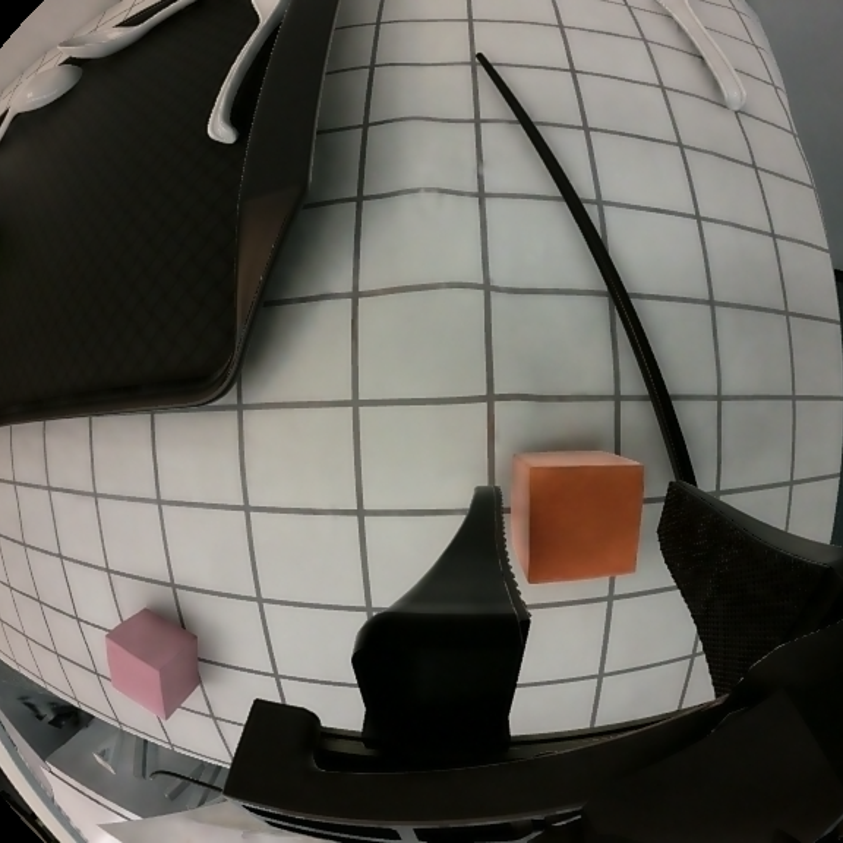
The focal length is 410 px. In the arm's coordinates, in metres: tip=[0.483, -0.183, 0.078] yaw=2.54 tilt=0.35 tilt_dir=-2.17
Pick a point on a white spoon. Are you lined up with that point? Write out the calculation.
White spoon: at (264, 30)
Spot straight below the gripper: (564, 492)
Error right in the picture ≈ -0.139 m
Error up in the picture ≈ 0.220 m
Picture right, in the arm's axes = (cos(yaw), sin(yaw)) = (cos(2.54), sin(2.54)) = (-0.824, 0.566)
Picture up, in the arm's axes = (-sin(yaw), cos(yaw)) = (-0.566, -0.824)
Move = error right × picture right + error up × picture up = -0.139 × (-0.824, 0.566) + 0.220 × (-0.566, -0.824) = (-0.010, -0.260) m
Goal = tip + move = (0.483, -0.183) + (-0.010, -0.260) = (0.473, -0.443) m
Length of the move = √((-0.010)² + (-0.260)²) = 0.260 m
Lined up (within 0.02 m)? 0.260 ≥ 0.02, so no
